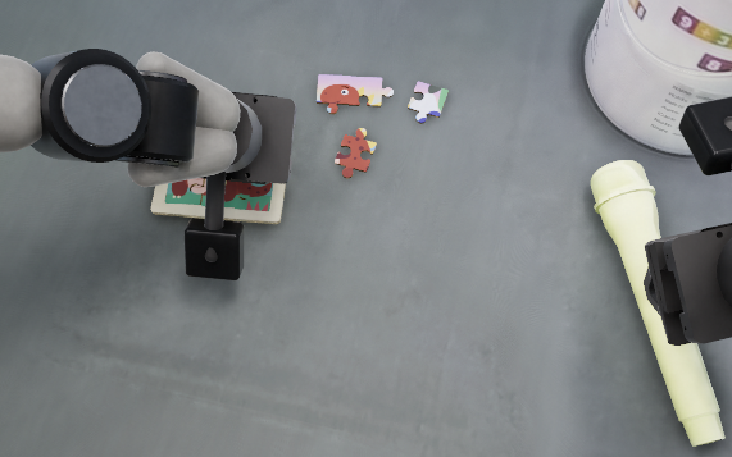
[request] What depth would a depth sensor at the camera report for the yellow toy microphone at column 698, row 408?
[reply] 64.7 cm
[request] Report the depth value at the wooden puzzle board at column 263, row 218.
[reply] 73.7 cm
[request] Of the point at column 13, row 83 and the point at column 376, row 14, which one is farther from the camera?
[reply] The point at column 376, row 14
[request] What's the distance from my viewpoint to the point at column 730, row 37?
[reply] 61.6 cm
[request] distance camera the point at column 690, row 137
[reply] 53.2 cm
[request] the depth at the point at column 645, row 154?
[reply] 76.7 cm
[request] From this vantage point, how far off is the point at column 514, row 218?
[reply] 74.3 cm
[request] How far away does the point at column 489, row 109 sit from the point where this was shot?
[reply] 78.6 cm
